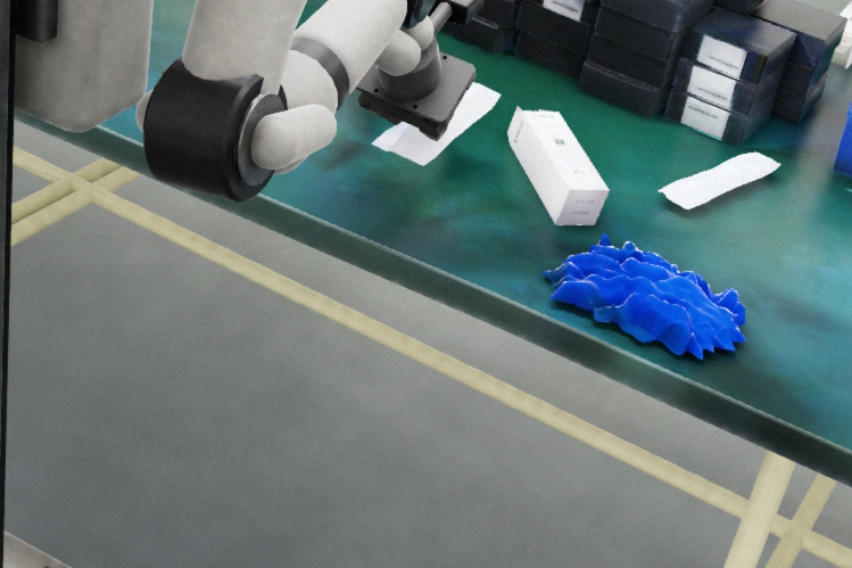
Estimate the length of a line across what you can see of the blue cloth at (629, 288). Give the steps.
Physical span ≈ 17.8 cm
Edges: (566, 259), (744, 341)
Span in the image = √((744 − 566)² + (341 − 259)²) = 196 px
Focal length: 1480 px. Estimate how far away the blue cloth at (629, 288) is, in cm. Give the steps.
Distance from the camera = focal length × physical span / span in the image = 1480 × 17.8 / 196 = 134.4 cm
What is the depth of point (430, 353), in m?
2.17
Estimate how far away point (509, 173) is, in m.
1.54
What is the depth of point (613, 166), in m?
1.59
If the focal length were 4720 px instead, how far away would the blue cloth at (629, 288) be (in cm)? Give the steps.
Distance from the camera = focal length × physical span / span in the image = 4720 × 17.8 / 196 = 428.7 cm
